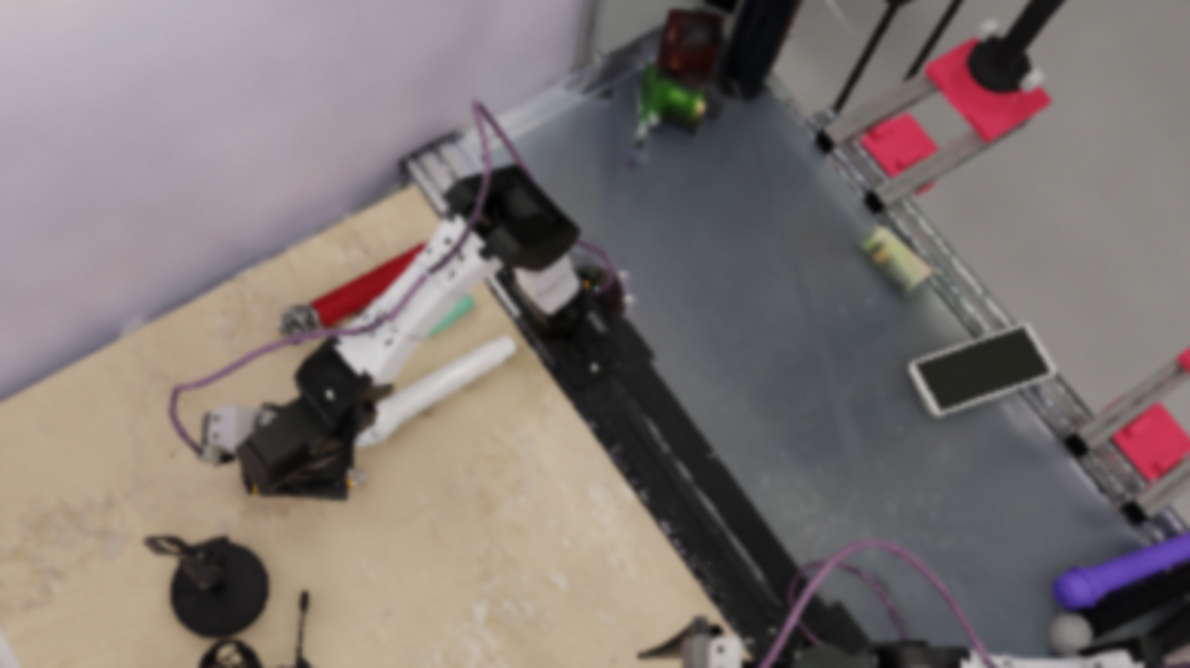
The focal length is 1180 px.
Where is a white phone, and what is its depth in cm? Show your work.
Pixel: (956, 382)
Endpoints: (972, 342), (991, 398)
Size in the image = sqrt((991 - 972)^2 + (398 - 342)^2) = 59 px
Physical size: about 8.0 cm
Depth = focal length * physical size / size in the image = 1180 * 8.0 / 59 = 160.0 cm
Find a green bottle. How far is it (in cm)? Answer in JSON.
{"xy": [678, 114], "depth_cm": 162.3}
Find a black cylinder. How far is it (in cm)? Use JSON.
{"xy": [761, 47], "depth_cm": 162.0}
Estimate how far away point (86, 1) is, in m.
1.012
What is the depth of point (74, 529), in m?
1.381
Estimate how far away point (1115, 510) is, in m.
1.525
